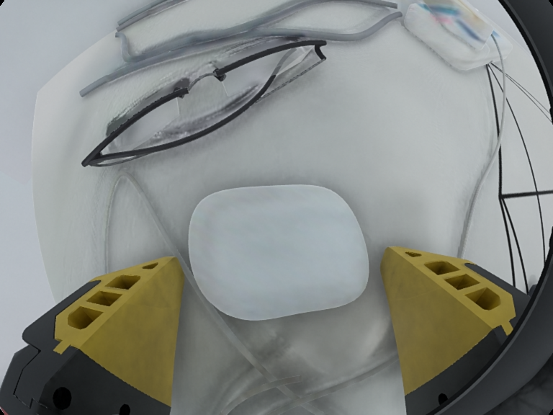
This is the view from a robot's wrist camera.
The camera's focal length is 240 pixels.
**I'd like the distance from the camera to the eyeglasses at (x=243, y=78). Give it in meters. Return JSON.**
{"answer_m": 0.119}

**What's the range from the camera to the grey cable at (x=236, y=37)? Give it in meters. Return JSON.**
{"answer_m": 0.150}

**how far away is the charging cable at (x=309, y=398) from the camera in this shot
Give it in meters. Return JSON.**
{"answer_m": 0.076}

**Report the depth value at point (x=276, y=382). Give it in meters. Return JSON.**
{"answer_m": 0.077}

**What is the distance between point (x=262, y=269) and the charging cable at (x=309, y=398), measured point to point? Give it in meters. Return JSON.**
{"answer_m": 0.062}

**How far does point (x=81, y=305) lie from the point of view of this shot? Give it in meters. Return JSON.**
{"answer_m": 0.050}

